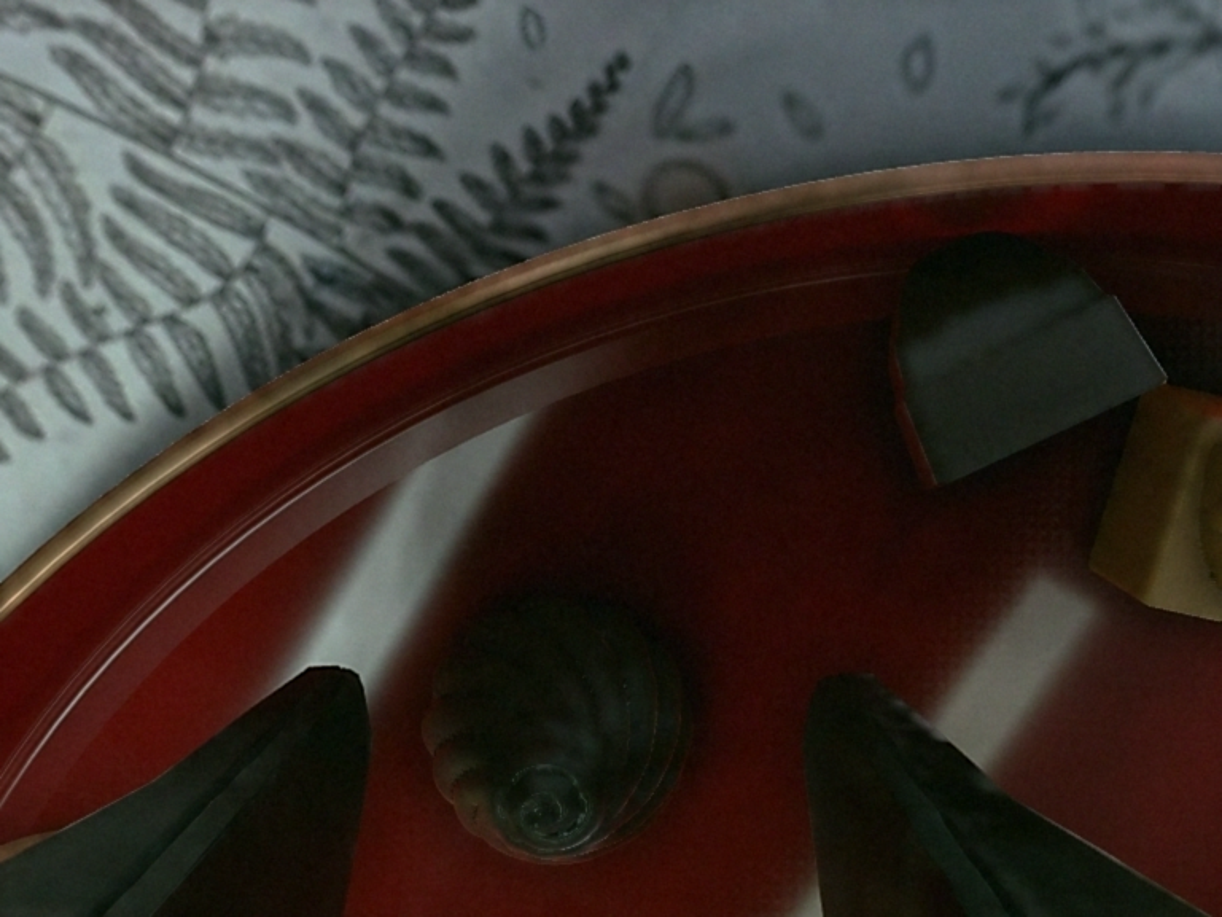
[request] width of the dark chocolate at 537,721?
[reply] 28 mm
